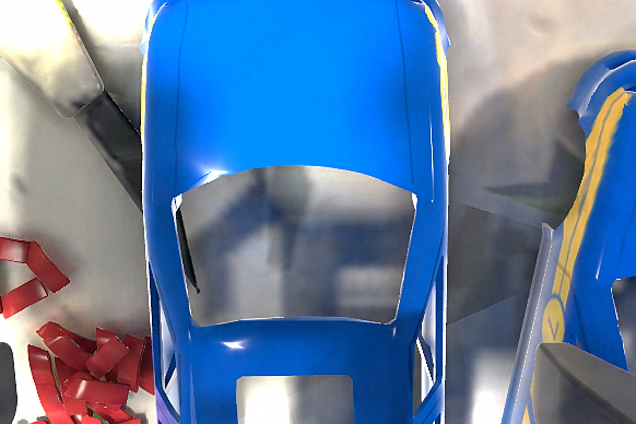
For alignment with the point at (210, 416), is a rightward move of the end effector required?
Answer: no
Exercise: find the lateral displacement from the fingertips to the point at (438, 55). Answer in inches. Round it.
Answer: right by 1 in
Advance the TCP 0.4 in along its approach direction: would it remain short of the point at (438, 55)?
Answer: yes
